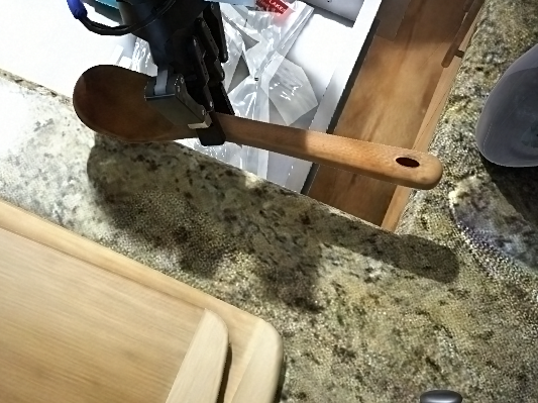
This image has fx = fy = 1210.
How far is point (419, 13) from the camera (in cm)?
216.6
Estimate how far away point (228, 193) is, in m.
1.082
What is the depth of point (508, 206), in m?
1.099
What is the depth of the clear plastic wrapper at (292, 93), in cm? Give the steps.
Real size ≈ 5.6 cm
Edge pixels: (276, 69), (305, 112)
Apparent size = √((305 - 276)² + (112 - 69)²) = 52 px
Distance from the camera = focal length × real size / apparent size = 1210 × 5.6 / 52 = 130.3 cm
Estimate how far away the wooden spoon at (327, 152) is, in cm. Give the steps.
Real size ≈ 2.7 cm
Edge pixels: (325, 165), (331, 134)
Apparent size = √((331 - 325)² + (165 - 134)²) = 32 px
Distance from the camera = focal length × real size / apparent size = 1210 × 2.7 / 32 = 102.1 cm
